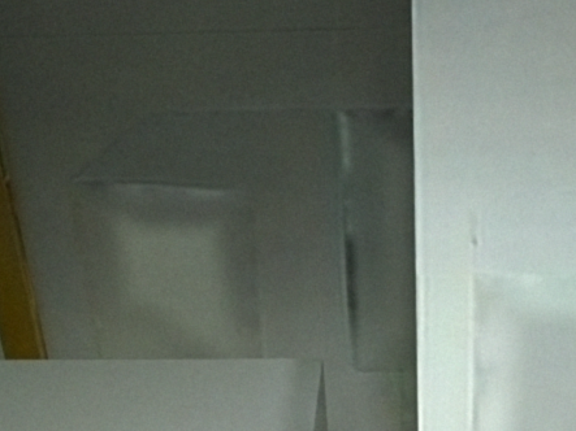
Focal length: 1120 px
> What's the camera's distance to the spot at (533,81) in cm?
The camera is 96.1 cm from the spot at (533,81).
> Depth of the spot at (515,331) from the viewer in cm?
The spot at (515,331) sits about 107.9 cm away.
> Guess how far the spot at (533,82) is from the lens. (Unit: cm)
The depth is 96.2 cm.
> Can you measure the spot at (264,408) to the spot at (533,82) in cm?
Best guess: 37.6 cm.
> For this image, determine the depth of the spot at (264,408). (Unit: cm)
It's about 100.8 cm away.
